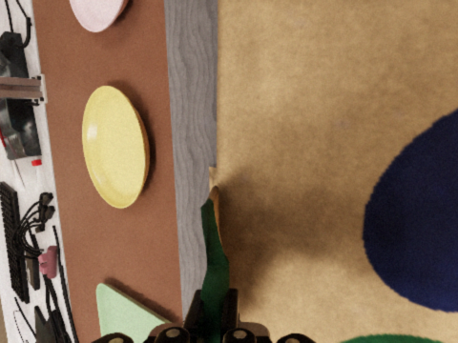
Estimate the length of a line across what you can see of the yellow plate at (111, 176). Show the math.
Real size ≈ 18.7 cm
Opposite edges: (103, 85), (128, 206)
Apparent size = sqrt((128 - 103)^2 + (206 - 85)^2) = 124 px
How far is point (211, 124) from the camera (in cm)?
20.5
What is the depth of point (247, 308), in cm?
20.3
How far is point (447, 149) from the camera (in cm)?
11.9
